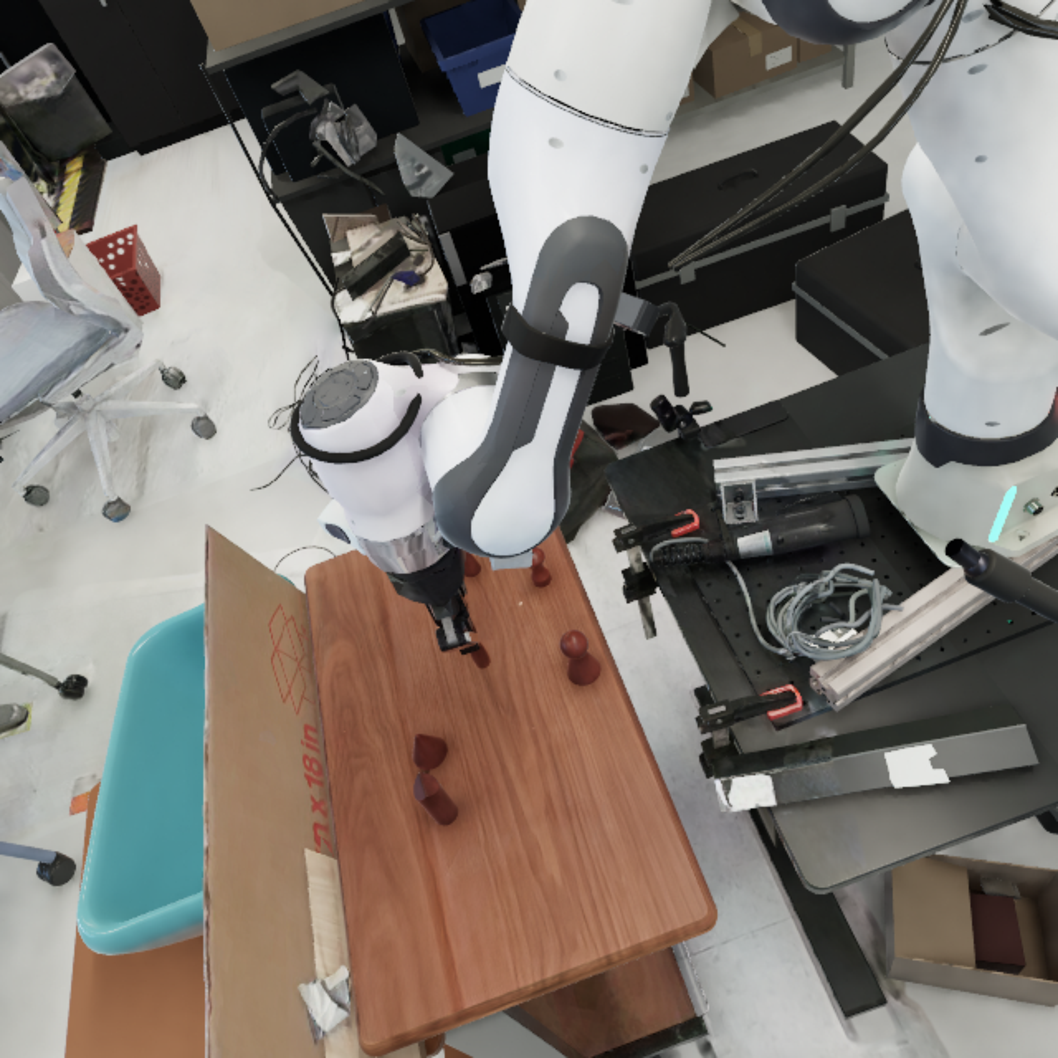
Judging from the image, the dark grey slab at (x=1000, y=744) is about 290mm long.
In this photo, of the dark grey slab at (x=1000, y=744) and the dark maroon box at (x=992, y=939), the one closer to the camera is the dark grey slab.
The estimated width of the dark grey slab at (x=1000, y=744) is 60mm.
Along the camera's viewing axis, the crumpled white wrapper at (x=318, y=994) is 766mm out.
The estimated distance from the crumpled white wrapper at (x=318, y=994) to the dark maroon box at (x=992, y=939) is 1017mm.
